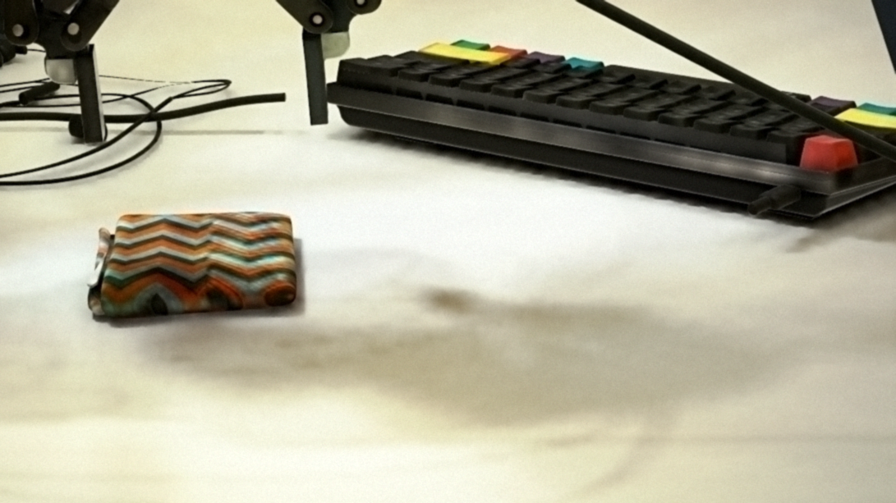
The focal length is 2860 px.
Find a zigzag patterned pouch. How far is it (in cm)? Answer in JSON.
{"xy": [222, 259], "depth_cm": 117.7}
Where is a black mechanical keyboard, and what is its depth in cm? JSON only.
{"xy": [750, 141], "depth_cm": 122.0}
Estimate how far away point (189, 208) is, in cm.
129.1
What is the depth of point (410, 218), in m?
1.26
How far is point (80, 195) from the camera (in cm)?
132.1
